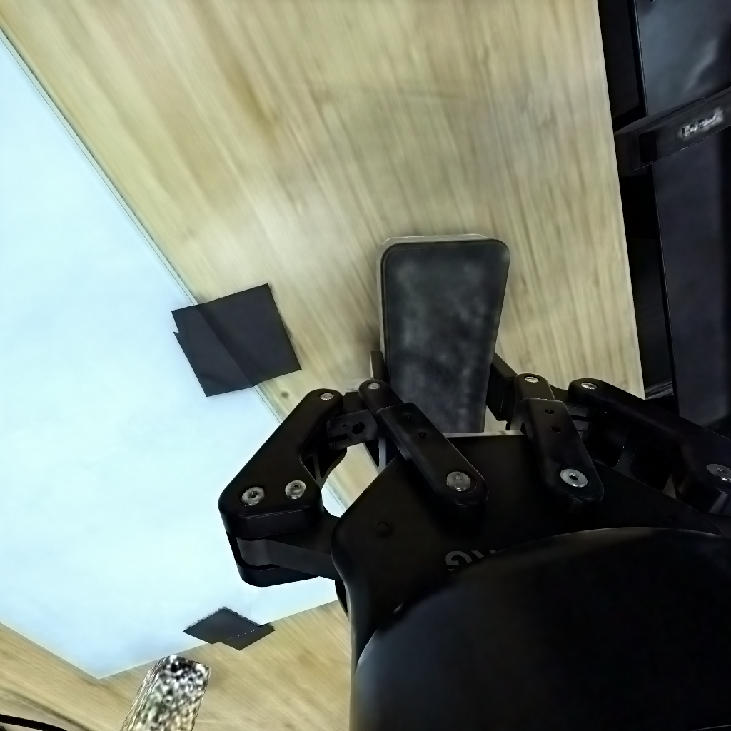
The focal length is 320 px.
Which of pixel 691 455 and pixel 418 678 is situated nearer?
pixel 418 678

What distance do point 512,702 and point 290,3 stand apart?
0.615 feet

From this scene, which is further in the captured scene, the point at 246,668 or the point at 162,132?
the point at 246,668

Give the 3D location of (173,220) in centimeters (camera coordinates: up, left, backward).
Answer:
(6.5, 8.6, -14.4)

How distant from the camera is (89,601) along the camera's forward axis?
0.811 feet

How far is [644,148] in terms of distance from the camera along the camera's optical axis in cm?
14.8

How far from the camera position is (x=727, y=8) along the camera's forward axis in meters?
0.15

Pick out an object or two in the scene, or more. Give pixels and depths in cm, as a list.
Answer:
- tall speckled block [154,709]: 25.5 cm
- black tape [225,339]: 16.3 cm

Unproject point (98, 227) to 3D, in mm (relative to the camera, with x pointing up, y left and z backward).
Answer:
(61, 117, -140)

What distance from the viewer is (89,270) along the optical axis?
148mm

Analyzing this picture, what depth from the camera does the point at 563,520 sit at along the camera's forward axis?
6.9 centimetres

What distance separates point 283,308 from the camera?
6.34 inches

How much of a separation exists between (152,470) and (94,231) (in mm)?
136

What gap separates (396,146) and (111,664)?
45.6 cm

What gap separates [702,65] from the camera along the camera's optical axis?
16.2 centimetres

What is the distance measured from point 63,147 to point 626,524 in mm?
222

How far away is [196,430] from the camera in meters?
0.18
